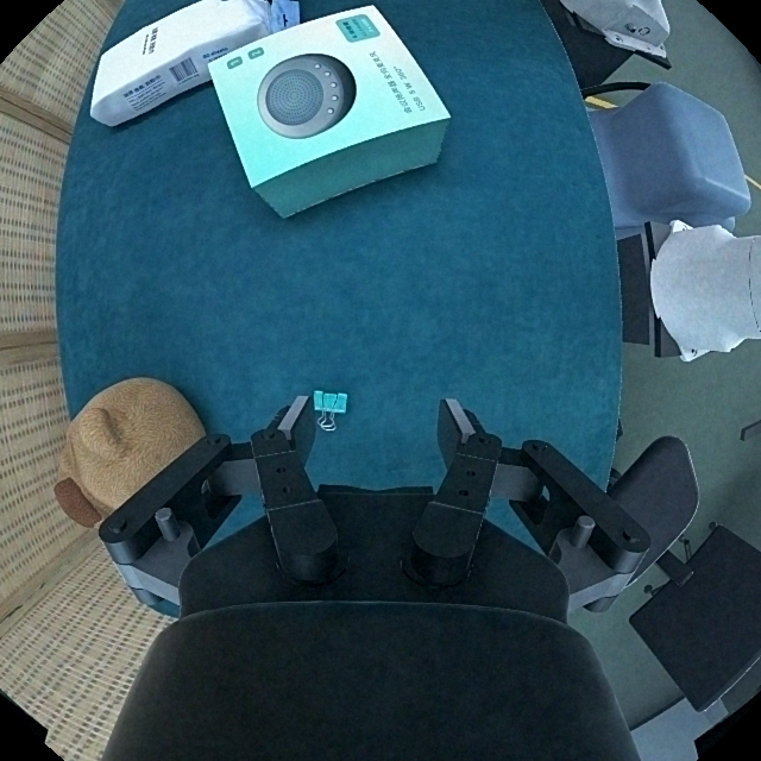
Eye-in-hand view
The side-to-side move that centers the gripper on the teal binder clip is 1.8 inches to the left.
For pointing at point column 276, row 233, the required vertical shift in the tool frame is up.
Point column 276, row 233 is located 9.5 inches from the end effector's fingertips.
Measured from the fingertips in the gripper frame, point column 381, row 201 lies 0.1 inches to the right, 5.3 inches up and 7.8 inches forward.
